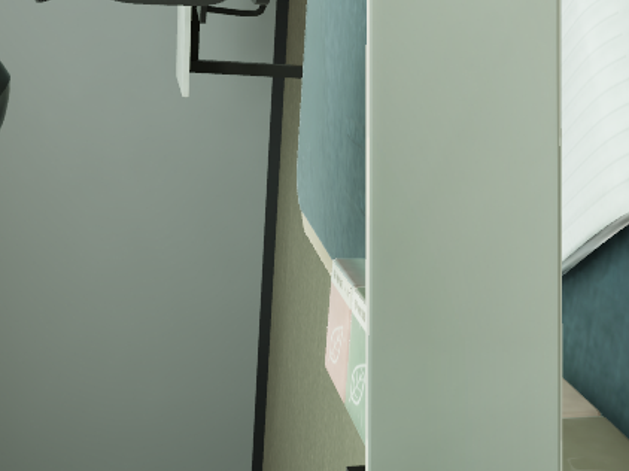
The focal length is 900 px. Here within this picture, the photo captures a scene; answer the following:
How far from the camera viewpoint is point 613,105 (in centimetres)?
29.7

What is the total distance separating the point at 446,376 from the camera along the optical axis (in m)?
0.10

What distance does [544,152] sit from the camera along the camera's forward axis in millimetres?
103

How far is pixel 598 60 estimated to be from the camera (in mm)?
306

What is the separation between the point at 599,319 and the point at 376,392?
0.25 m

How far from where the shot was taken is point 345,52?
0.76 metres

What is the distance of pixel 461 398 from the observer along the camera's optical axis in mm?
104

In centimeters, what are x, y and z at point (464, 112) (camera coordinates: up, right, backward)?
(1.4, 1.7, -10.4)

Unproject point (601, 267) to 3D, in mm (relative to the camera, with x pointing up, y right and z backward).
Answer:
(-12, 108, -334)

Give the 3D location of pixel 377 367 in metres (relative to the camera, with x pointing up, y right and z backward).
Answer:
(-0.015, 0.007, -0.105)

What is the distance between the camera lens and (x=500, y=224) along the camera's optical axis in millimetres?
104

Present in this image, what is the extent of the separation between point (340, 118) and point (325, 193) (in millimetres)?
86

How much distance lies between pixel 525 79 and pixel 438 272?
2.5cm

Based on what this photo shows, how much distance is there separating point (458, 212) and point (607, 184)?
21.3cm

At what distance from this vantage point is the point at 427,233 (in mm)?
104

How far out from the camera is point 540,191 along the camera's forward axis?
103 mm

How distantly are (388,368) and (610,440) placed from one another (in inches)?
9.17
